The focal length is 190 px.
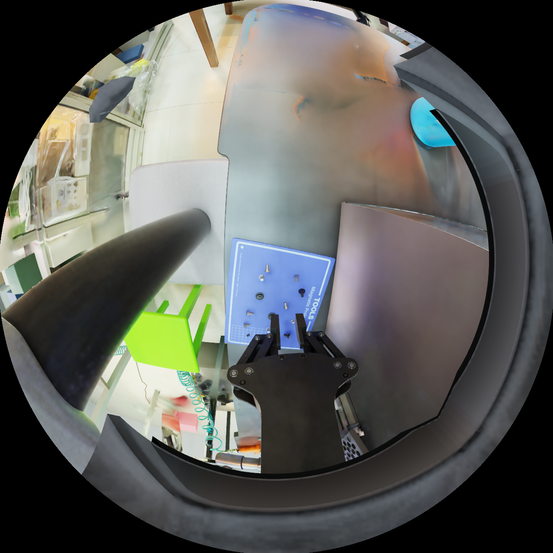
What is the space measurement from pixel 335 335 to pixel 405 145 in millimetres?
246

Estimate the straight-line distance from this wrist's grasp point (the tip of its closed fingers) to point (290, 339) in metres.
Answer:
0.081

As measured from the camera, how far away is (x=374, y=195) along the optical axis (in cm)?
17.9

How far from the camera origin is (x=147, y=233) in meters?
0.275

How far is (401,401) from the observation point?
0.088m

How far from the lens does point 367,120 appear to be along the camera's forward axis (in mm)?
141

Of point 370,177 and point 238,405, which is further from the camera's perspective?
point 238,405

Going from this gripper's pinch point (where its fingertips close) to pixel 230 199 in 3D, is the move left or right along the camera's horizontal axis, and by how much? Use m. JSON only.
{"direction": "left", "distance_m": 0.054}

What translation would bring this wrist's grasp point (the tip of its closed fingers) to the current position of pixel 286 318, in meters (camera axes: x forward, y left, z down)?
(0.050, -0.002, 0.009)

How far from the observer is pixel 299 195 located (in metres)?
0.174

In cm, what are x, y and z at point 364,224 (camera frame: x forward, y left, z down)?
(14.0, -7.1, -4.2)

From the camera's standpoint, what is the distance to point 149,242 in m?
0.264

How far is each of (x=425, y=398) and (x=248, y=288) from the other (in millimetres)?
190

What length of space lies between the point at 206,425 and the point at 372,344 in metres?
0.810

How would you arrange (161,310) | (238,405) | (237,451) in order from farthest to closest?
1. (161,310)
2. (237,451)
3. (238,405)

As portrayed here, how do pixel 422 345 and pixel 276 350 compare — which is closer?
pixel 422 345

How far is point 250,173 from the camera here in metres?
0.161

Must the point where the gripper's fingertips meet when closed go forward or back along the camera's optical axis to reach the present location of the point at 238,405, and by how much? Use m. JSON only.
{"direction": "forward", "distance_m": 0.145}

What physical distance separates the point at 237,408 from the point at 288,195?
40.7 centimetres

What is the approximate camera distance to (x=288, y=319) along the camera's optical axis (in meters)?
0.234

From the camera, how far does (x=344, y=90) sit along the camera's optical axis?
124 mm

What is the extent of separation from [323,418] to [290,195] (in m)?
0.181

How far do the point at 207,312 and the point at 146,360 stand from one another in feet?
1.424

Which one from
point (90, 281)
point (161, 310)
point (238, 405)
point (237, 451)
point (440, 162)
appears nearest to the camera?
point (90, 281)

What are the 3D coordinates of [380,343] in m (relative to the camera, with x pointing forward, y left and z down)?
(0.122, -0.077, 0.049)

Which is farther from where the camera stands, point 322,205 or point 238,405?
point 238,405

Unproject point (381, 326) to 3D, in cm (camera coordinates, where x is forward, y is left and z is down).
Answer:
(12.2, -7.6, 3.6)
